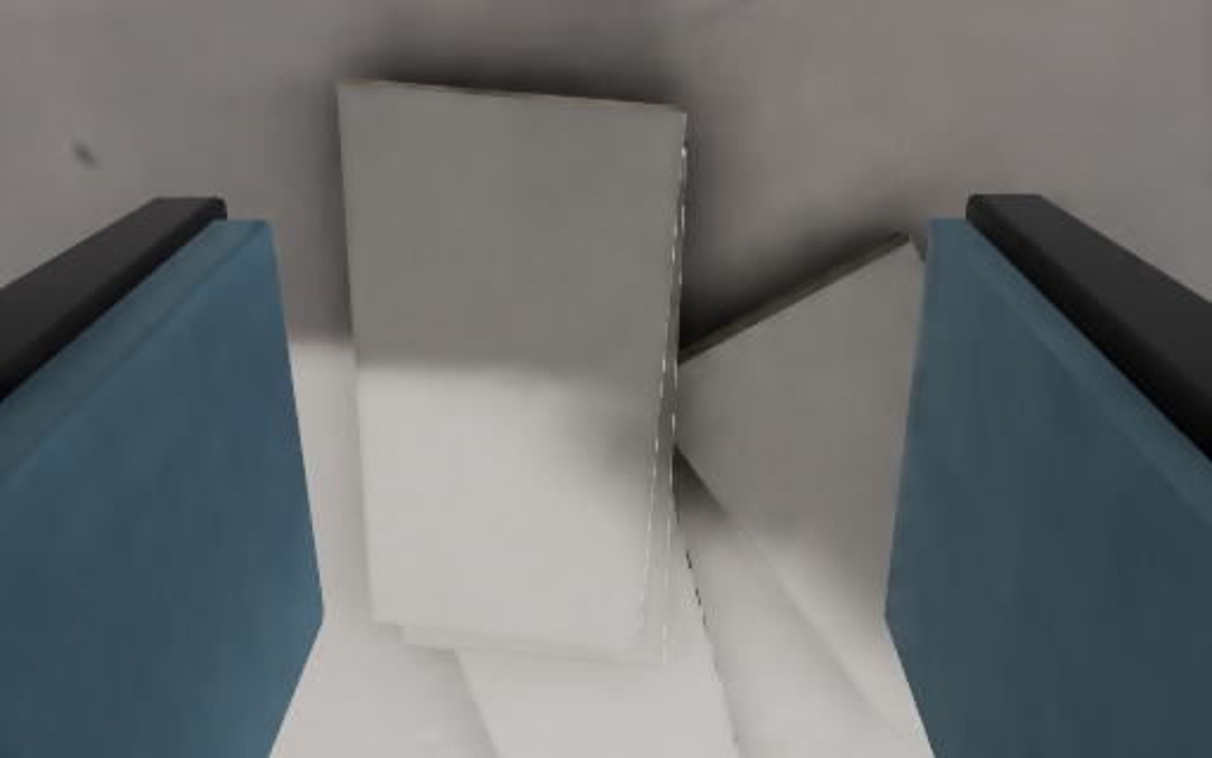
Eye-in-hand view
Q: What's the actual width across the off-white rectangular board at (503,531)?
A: About 3.6 cm
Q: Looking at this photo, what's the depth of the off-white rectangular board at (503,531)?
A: About 13.9 cm
